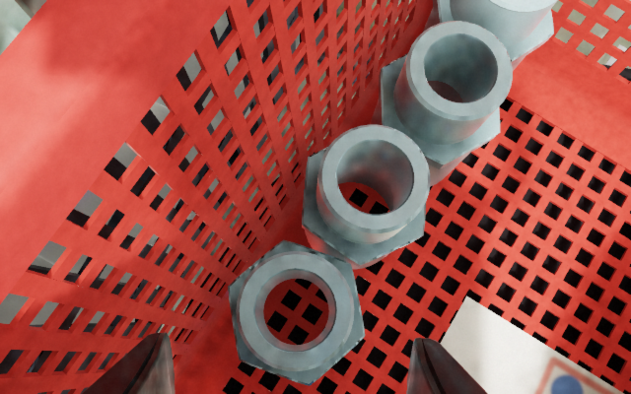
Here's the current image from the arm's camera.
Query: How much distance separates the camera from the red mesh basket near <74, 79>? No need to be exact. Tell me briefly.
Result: Roughly 3 inches.
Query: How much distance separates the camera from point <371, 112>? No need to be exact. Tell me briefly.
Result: Roughly 8 inches.
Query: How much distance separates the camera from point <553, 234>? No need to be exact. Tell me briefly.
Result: Roughly 7 inches.
